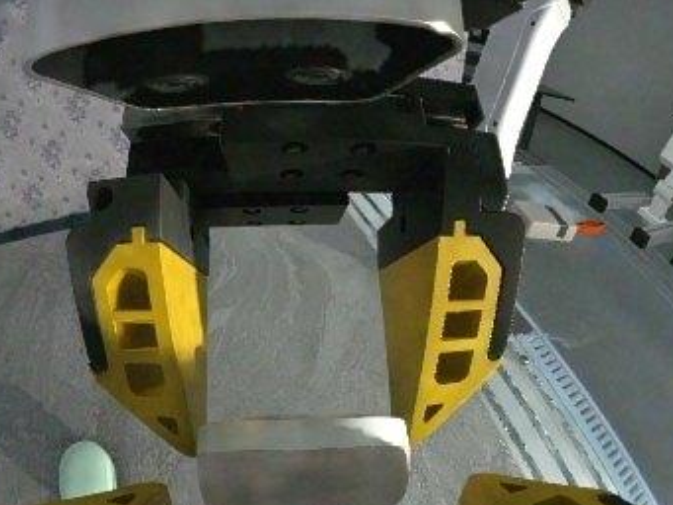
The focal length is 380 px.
A straight line from the surface at (439, 502) to the white oval charging case seen at (336, 466) would be 21.6 centimeters long.
From the lens, the white oval charging case seen at (336, 466) is about 7.6 centimeters away.
The distance from the camera to the surface at (439, 502) comes out to 22.8 centimeters.
In this image, the depth of the surface at (75, 184) is roughly 48.8 centimeters.
The surface at (237, 287) lies at roughly 38.9 centimeters from the camera.
From where the picture was taken, the surface at (186, 500) is about 20.9 centimeters away.
The surface at (16, 373) lies at roughly 25.7 centimeters from the camera.
Along the camera's viewing axis, the surface at (385, 444) is 8.3 centimeters out.
